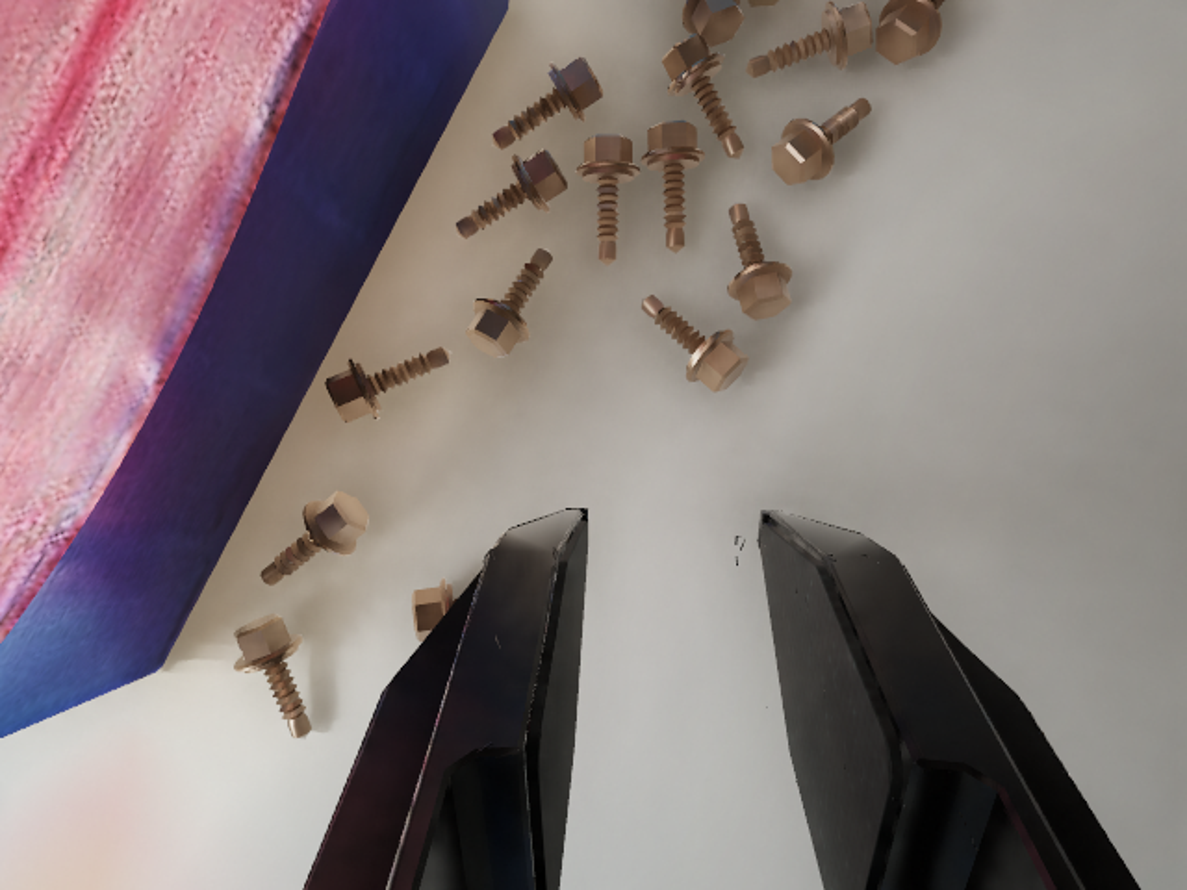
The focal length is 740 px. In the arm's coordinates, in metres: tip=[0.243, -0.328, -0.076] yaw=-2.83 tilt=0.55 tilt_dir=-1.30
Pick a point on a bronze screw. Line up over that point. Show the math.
Bronze screw: at (724, 369)
Where the gripper would land: (662, 520)
Offset right in the picture ≈ 0.009 m
Offset up in the picture ≈ 0.025 m
Picture right, in the arm's axes = (cos(yaw), sin(yaw)) = (cos(-2.83), sin(-2.83)) = (-0.952, -0.307)
Picture up, in the arm's axes = (-sin(yaw), cos(yaw)) = (0.307, -0.952)
Move = offset right × picture right + offset up × picture up = 0.009 × (-0.952, -0.307) + 0.025 × (0.307, -0.952) = (-0.001, -0.027) m
New position = tip + move = (0.243, -0.328) + (-0.001, -0.027) = (0.242, -0.355) m
Distance to move = √((-0.001)² + (-0.027)²) = 0.027 m
Lined up to begin with (within 0.02 m)? 0.027 ≥ 0.02, so no
